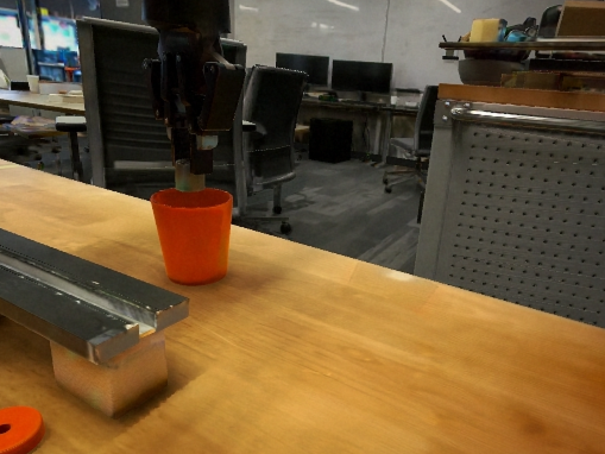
sensor-to-surface at 227,149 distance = 165.6 centimeters
more distant: the orange cup at 186,215 or the long black slab at 112,341 = the orange cup
camera distance difference the surface at 124,191 vs the surface at 409,315 = 112.8 centimeters
point-to-point distance the surface at 175,436–the surface at 409,315 = 22.9 centimeters
3D distance between the long black slab at 112,341 and the orange cup at 186,215 = 17.6 centimeters
the surface at 200,319 observed depth = 38.1 centimeters
